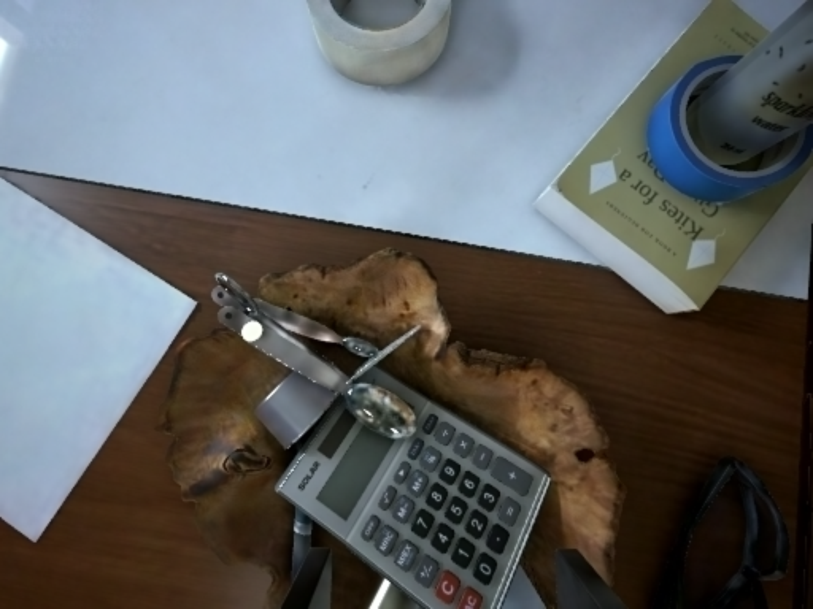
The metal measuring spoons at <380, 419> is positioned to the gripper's left.
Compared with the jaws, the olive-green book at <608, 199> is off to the right.
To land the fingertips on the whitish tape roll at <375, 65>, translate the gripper 37 mm to the left, 301 mm up and 124 mm forward.
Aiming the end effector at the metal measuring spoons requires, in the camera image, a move up.
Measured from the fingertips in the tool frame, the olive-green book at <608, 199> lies 135 mm to the right, 184 mm up and 111 mm forward.
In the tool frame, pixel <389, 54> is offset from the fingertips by 25 mm to the left, 302 mm up and 114 mm forward.
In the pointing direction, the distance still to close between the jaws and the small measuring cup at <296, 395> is 87 mm.
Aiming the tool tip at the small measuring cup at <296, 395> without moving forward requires 80 mm to the left and 47 mm up.
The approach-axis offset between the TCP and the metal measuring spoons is 96 mm.
